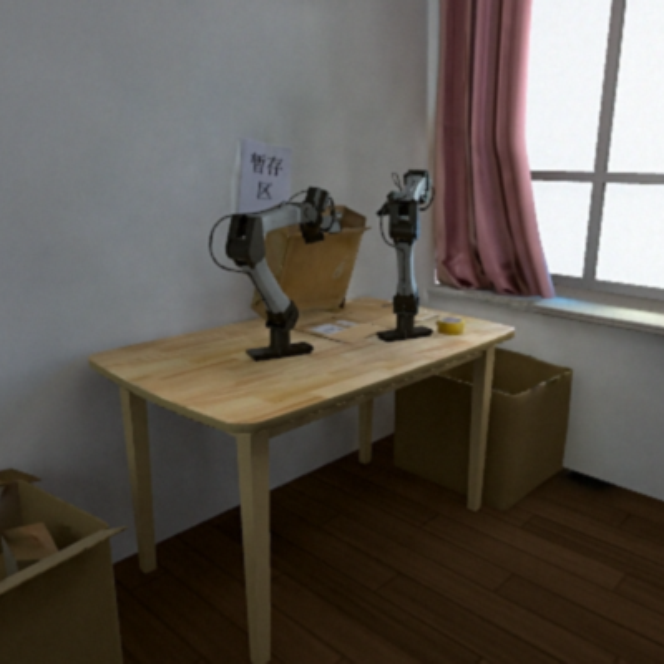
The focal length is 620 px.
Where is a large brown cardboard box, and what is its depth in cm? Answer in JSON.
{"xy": [517, 434], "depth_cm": 240.5}
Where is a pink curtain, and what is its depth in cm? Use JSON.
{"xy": [492, 136], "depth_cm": 259.9}
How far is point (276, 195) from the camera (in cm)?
230.0
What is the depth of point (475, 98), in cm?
259.5
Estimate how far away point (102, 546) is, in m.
1.435
